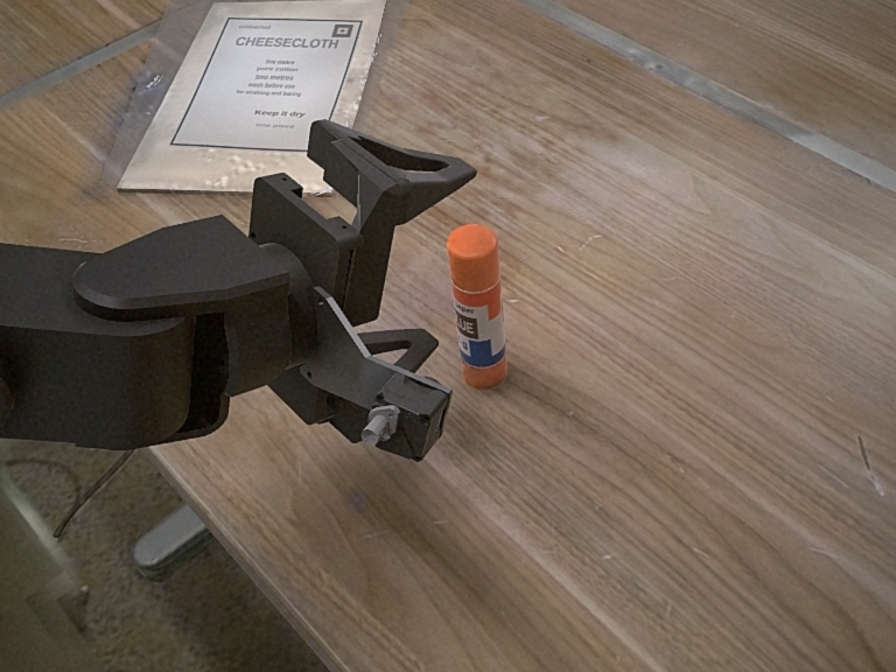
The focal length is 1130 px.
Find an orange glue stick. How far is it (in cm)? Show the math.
Pixel: (478, 314)
Endpoints: (458, 337), (505, 331)
Apparent size = √((505 − 458)² + (337 − 331)²) = 47 px
Physical size ≈ 2.6 cm
Distance from the camera = focal length × physical size / apparent size = 1130 × 2.6 / 47 = 62.5 cm
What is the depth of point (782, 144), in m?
0.77
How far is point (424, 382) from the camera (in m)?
0.47
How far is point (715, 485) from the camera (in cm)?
59.2
